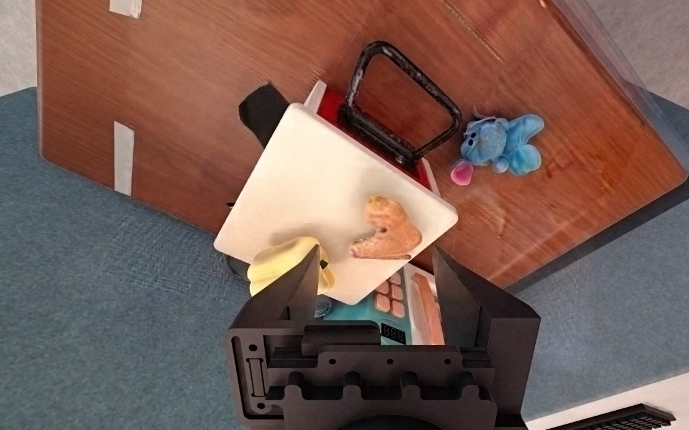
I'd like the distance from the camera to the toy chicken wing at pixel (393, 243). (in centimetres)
About 20.3 centimetres.
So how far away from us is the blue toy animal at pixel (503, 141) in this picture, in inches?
About 9.0 inches.
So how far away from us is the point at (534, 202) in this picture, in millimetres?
About 320 millimetres.
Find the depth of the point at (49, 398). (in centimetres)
About 22.0 centimetres.
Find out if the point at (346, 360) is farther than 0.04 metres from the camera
Yes.
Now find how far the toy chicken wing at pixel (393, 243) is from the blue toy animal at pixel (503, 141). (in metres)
About 0.130 metres.
